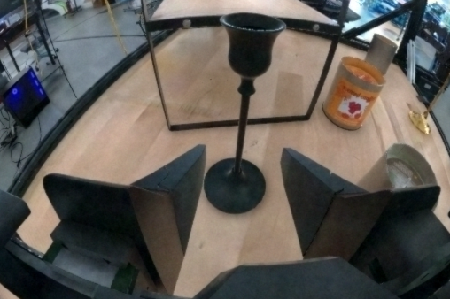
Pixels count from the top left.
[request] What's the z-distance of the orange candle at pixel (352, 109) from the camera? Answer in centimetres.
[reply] 24.2
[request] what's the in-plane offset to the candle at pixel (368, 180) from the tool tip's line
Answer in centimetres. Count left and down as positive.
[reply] (-12.1, 4.2)
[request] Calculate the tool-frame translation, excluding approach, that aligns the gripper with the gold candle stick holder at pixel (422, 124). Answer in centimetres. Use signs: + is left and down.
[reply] (-39.8, 3.4)
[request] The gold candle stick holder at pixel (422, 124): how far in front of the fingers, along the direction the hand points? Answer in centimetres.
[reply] 18.0
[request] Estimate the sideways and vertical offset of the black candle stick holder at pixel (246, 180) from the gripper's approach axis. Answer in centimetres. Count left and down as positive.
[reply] (-1.1, 6.9)
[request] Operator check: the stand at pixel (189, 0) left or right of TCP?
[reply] left
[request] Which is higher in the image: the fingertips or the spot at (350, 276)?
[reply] the fingertips
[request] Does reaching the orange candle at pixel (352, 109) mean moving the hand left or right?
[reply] right
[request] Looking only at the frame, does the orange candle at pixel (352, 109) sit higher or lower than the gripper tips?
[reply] higher
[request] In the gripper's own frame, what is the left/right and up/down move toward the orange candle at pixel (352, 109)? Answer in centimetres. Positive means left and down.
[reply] (-16.6, 1.0)
